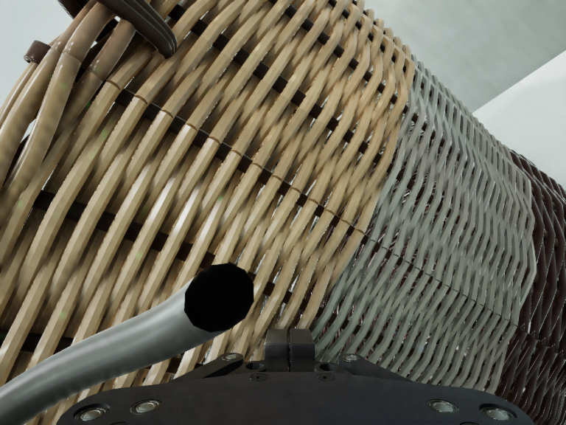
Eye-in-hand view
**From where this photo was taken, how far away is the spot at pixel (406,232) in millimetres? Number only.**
166

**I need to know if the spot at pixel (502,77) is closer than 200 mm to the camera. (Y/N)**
N

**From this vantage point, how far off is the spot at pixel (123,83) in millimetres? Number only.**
110

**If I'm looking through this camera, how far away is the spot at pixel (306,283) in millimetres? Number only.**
140

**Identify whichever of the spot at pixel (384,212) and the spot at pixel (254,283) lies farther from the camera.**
spot at pixel (384,212)

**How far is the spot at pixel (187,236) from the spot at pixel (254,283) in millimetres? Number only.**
30

